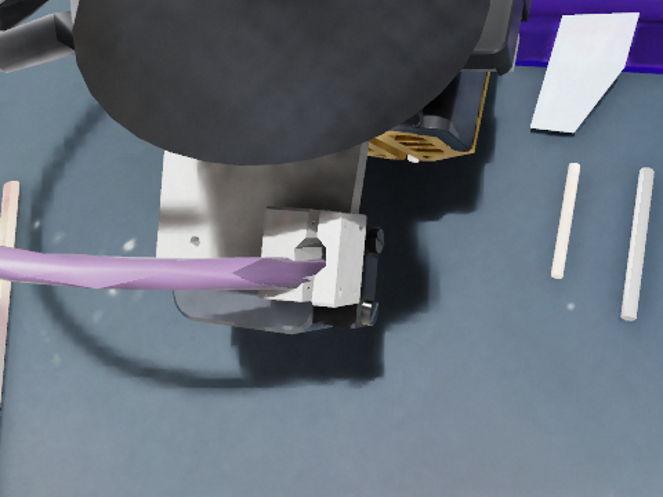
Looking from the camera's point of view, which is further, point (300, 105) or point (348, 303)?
point (348, 303)

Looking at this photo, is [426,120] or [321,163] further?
[426,120]

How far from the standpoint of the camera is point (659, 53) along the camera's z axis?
0.341m

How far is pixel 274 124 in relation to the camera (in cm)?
13.6

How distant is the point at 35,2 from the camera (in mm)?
180

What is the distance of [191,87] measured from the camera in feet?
0.412

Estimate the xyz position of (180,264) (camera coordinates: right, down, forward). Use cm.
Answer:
(-2.8, 0.3, 16.6)

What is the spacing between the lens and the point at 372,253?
8.53 inches

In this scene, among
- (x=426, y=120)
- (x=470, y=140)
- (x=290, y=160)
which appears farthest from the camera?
(x=470, y=140)

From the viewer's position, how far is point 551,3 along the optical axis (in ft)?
1.174

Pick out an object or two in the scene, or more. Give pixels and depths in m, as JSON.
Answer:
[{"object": "white stick", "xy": [641, 207], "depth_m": 0.315}]

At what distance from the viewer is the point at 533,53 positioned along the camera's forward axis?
0.359 metres

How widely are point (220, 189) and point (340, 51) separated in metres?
0.098

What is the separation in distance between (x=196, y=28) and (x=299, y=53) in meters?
0.015

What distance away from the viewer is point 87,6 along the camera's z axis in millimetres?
110

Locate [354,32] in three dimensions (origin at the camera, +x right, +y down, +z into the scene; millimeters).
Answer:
(3, -30, 122)

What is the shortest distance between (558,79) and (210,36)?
0.828 ft

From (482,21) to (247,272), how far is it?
0.070m
